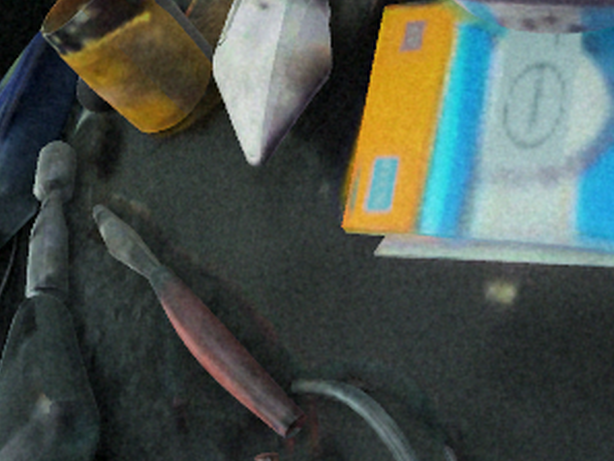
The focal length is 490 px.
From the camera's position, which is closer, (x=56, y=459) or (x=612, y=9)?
(x=612, y=9)

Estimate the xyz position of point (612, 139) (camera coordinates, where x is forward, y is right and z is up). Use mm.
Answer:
(128, 92, 30)

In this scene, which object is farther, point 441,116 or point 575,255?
point 441,116

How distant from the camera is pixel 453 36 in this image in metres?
0.17

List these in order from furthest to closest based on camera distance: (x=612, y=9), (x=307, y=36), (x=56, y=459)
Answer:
(x=307, y=36) → (x=56, y=459) → (x=612, y=9)

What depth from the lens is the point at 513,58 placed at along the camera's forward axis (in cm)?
15.4

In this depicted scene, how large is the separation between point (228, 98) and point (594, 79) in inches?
5.27

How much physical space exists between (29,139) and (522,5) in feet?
0.90

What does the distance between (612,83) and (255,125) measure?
0.407 ft

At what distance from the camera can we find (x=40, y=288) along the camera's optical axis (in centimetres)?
22.1

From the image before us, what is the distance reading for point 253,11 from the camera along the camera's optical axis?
7.29 inches

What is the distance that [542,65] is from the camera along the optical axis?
0.484ft

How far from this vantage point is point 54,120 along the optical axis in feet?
0.94

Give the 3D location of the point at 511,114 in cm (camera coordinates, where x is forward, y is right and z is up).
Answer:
(14.8, 6.6, 3.9)

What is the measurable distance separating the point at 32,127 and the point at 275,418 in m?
0.24

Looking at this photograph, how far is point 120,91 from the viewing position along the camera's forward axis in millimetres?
213

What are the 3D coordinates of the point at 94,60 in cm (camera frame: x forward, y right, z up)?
(19.6, -9.6, 7.5)

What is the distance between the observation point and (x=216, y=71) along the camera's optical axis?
20.2 cm

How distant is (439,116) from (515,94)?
0.090 feet

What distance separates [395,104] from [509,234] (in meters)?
0.07

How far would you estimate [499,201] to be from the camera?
140 millimetres

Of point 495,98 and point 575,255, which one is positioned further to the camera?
point 495,98

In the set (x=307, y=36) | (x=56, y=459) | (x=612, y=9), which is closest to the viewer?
(x=612, y=9)
